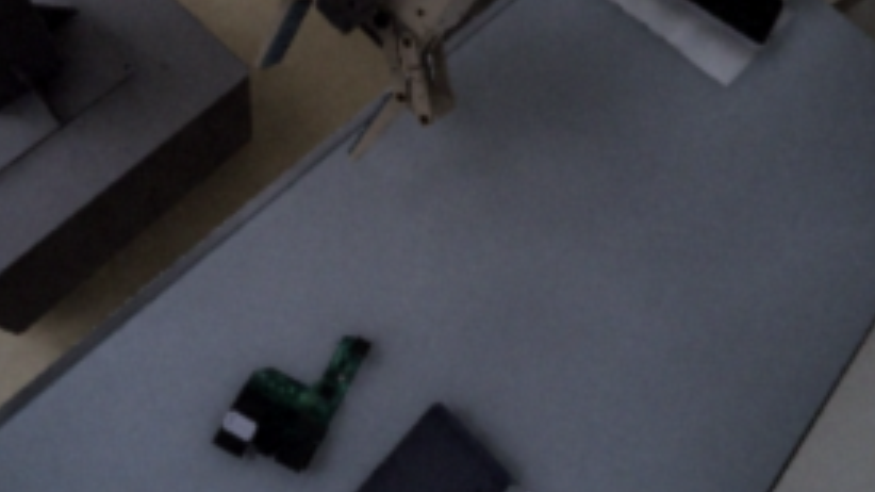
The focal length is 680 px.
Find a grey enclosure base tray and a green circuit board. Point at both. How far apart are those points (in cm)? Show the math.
Grey enclosure base tray: at (423, 474), depth ~ 44.1 cm
Green circuit board: at (263, 423), depth ~ 43.5 cm
Gap in the image plane ~ 10.8 cm
Depth gap = 44.1 - 43.5 = 0.6 cm
Straight-line distance = sqrt(gap in the image plane**2 + depth gap**2) = sqrt(10.8**2 + 0.6**2) = 10.8 cm
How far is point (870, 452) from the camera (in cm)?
43.4
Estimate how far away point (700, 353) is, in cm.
50.5
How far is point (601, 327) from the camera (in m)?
0.499
